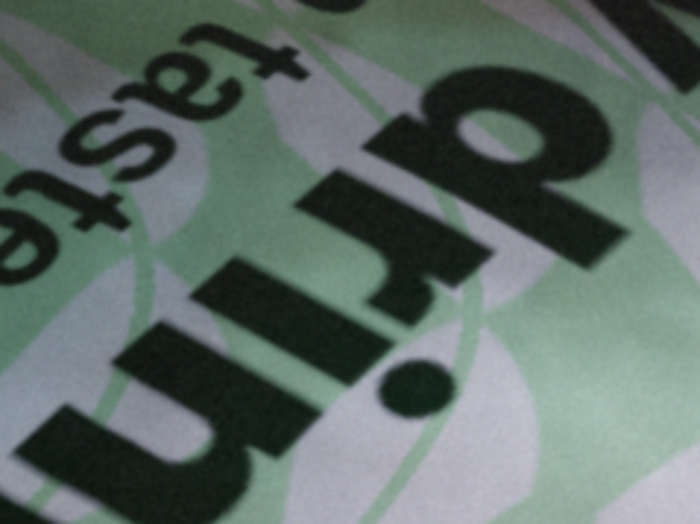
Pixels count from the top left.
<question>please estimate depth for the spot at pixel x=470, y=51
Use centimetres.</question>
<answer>About 14 cm from the camera.</answer>
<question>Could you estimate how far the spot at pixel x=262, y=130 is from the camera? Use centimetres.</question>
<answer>That's 13 cm.</answer>
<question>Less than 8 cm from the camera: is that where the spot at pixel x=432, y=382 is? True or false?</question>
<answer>false</answer>
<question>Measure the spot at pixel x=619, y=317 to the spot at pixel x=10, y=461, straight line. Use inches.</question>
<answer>I get 1 in.</answer>
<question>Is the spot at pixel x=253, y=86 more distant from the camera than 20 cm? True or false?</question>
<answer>false</answer>
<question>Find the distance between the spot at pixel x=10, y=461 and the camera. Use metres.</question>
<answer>It's 0.12 m away.</answer>
